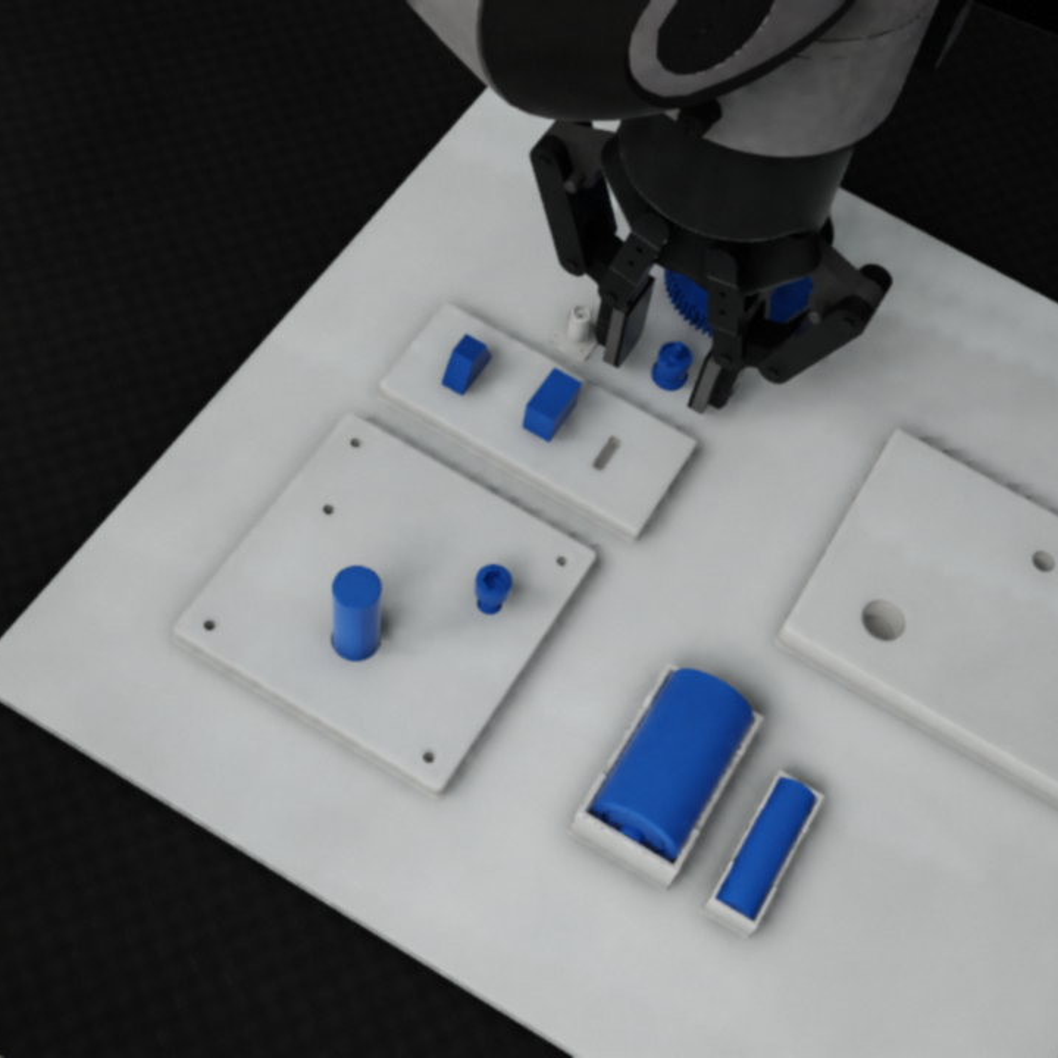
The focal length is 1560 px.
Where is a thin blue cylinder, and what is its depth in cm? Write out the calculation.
Position in the image: (758, 848)
Edge pixels: (734, 909), (799, 783)
Size in pixels = sqrt((799 - 734)^2 + (909 - 783)^2) = 142 px
True size ≈ 5.0 cm
Distance from the camera = focal length * true size / size in pixels = 1560 * 5.0 / 142 = 54.9 cm
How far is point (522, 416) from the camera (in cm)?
60.3
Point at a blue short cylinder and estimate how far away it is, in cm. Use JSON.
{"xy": [354, 634], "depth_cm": 52.7}
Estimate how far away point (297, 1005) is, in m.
0.500
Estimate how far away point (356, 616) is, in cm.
51.4
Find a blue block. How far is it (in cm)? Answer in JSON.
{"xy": [562, 393], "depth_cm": 59.1}
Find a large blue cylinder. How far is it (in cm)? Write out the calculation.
Position in the image: (676, 778)
Edge pixels: (630, 837), (723, 682)
Size in pixels = sqrt((723 - 630)^2 + (837 - 682)^2) = 181 px
True size ≈ 6.2 cm
Distance from the camera = focal length * true size / size in pixels = 1560 * 6.2 / 181 = 53.4 cm
